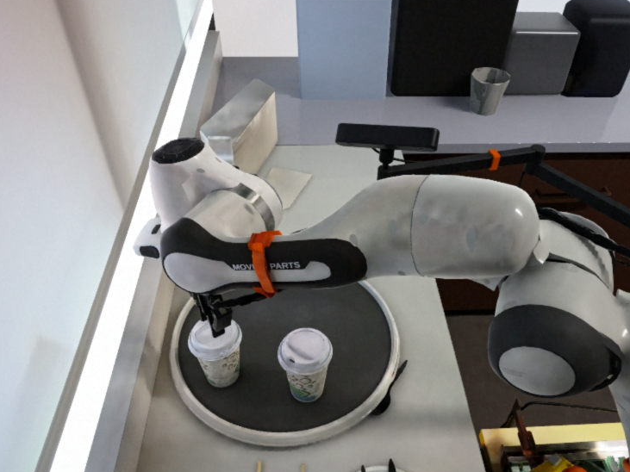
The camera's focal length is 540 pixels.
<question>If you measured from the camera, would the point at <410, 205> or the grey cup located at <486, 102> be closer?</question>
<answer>Going with the point at <410, 205>.</answer>
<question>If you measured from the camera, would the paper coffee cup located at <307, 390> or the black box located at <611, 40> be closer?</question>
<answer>Going with the paper coffee cup.</answer>
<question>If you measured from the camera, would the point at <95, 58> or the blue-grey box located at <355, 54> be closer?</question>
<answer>Going with the point at <95, 58>.</answer>
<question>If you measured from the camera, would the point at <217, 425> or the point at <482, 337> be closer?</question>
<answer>Going with the point at <217, 425>.</answer>
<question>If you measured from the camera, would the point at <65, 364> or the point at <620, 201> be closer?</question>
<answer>Going with the point at <65, 364>.</answer>
